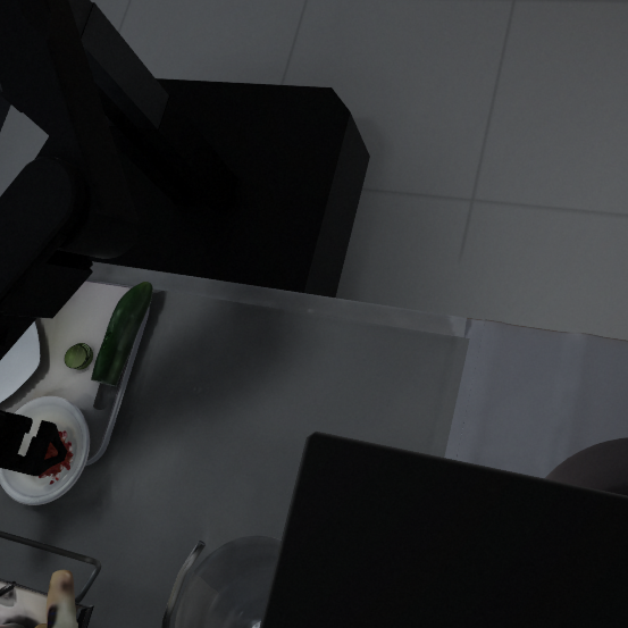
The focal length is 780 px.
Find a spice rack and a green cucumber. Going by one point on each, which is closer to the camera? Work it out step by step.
Spice rack: at (23, 603), depth ≈ 75.1 cm
Green cucumber: at (120, 344), depth ≈ 108.5 cm
Depths: 75.1 < 108.5
Answer: spice rack
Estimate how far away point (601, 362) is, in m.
0.948
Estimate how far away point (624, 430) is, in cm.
91.7
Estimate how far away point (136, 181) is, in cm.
190.4
